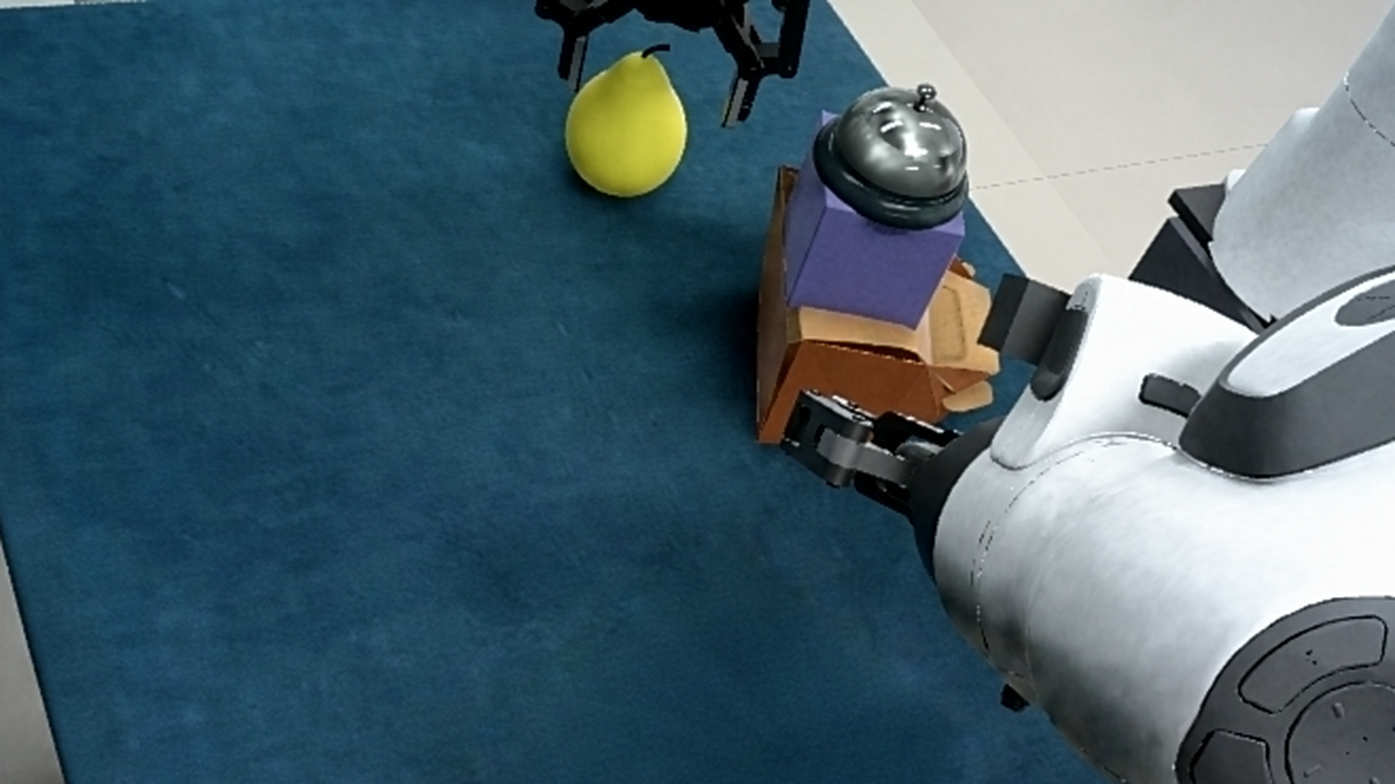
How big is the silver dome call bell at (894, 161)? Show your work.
Physical span ≈ 7.2 cm
Edge pixels: (861, 95), (927, 228)
Span in pixels = √((927 − 861)² + (228 − 95)²) = 148 px
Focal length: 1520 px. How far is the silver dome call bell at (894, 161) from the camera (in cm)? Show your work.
Distance from the camera = focal length × physical span / span in pixels = 1520 × 7.2 / 148 = 73.9 cm
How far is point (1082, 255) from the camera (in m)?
2.18
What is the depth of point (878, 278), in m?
0.77
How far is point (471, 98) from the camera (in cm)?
94.1
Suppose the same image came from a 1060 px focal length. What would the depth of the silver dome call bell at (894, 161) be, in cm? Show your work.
Distance from the camera = focal length × physical span / span in pixels = 1060 × 7.2 / 148 = 51.6 cm
